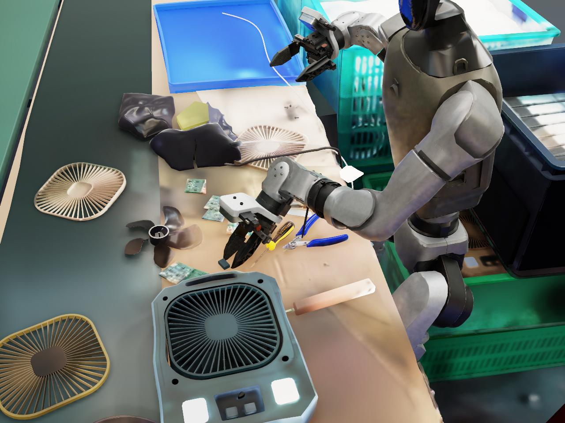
> Which one is deeper in the image, the blue grey fan at (251, 360) or the blue handled pliers at (318, 243)? Reply in plain English.
The blue handled pliers is further away.
> ok so the surface at (502, 59) and the surface at (38, 1), which one is further away from the camera in this shot
Reply in plain English.
The surface at (38, 1), by depth.
> Looking at this photo, what's the depth of the dark propeller at (172, 219)? Reply in plain English.
That's 3.6 ft.
> Distance of the surface at (502, 59) relative to the blue grey fan at (251, 360)? Reply in plain English.
Roughly 3.8 ft.
